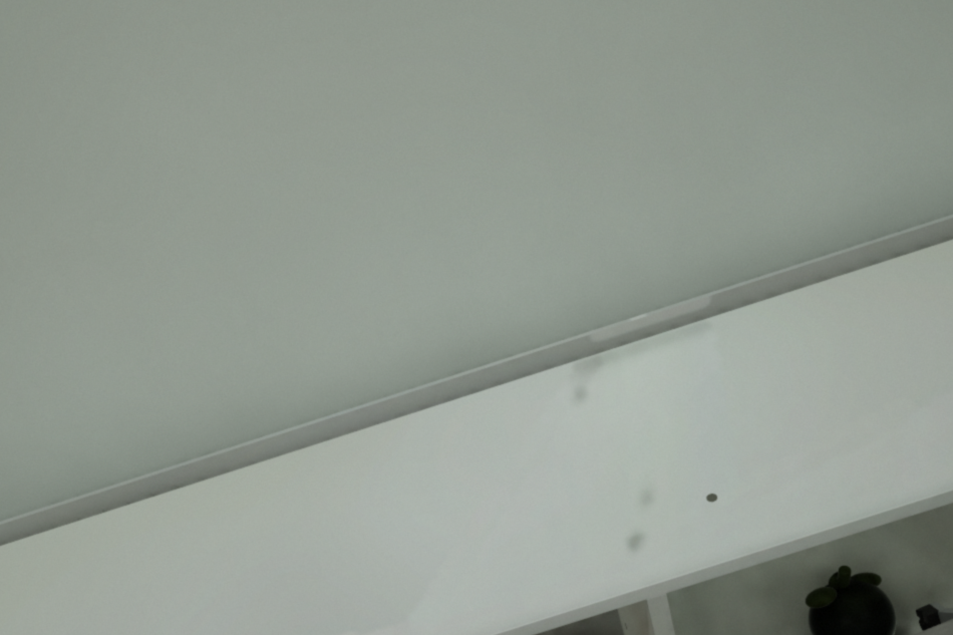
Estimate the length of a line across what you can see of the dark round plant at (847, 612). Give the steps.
Physical size ≈ 5.7 cm
Edge pixels: (809, 628), (887, 596)
Apparent size = sqrt((887 - 809)^2 + (628 - 596)^2) = 84 px
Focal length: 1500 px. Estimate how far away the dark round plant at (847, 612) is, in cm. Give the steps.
Depth = focal length * physical size / apparent size = 1500 * 5.7 / 84 = 101.8 cm
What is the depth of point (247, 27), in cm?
81.3
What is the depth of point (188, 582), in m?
0.935
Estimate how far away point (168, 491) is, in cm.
102.3
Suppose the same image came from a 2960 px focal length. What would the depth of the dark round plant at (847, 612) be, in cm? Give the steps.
Depth = focal length * physical size / apparent size = 2960 * 5.7 / 84 = 200.9 cm
